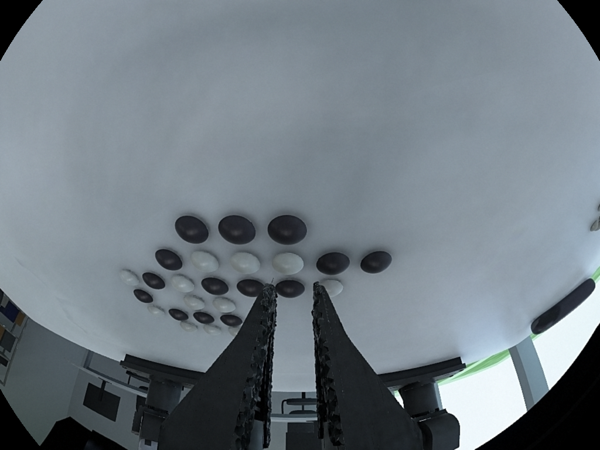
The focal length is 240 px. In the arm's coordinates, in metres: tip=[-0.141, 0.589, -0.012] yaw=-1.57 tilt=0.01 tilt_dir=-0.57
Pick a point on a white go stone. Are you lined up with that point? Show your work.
White go stone: at (282, 266)
Where the gripper would land: (294, 264)
Offset right in the picture: about -0.006 m
Offset up in the picture: about -0.001 m
Picture right, in the arm's axes = (cos(yaw), sin(yaw)) = (cos(-1.57), sin(-1.57)) = (0.001, -1.000)
Picture up, in the arm's axes = (-sin(yaw), cos(yaw)) = (1.000, 0.001)
Move = offset right * picture right + offset up * picture up = -0.006 * (0.001, -1.000) + (-0.001) * (1.000, 0.001) = (-0.001, 0.006) m
New position = tip + move = (-0.141, 0.589) + (-0.001, 0.006) = (-0.142, 0.595) m
Distance to move = sqrt((-0.001)^2 + 0.006^2) = 0.006 m
Lined up (within 0.02 m)? 0.006 < 0.02, so yes
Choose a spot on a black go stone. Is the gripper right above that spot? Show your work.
Black go stone: at (246, 285)
Where the gripper would land: (294, 264)
Offset right in the picture: about -0.028 m
Offset up in the picture: about -0.021 m
Picture right, in the arm's axes = (cos(yaw), sin(yaw)) = (cos(-1.57), sin(-1.57)) = (0.001, -1.000)
Picture up, in the arm's axes = (-sin(yaw), cos(yaw)) = (1.000, 0.001)
Move = offset right * picture right + offset up * picture up = -0.028 * (0.001, -1.000) + (-0.021) * (1.000, 0.001) = (-0.021, 0.028) m
New position = tip + move = (-0.141, 0.589) + (-0.021, 0.028) = (-0.162, 0.617) m
Distance to move = sqrt((-0.021)^2 + 0.028^2) = 0.035 m
Lined up (within 0.02 m)? 0.035 >= 0.02, so no
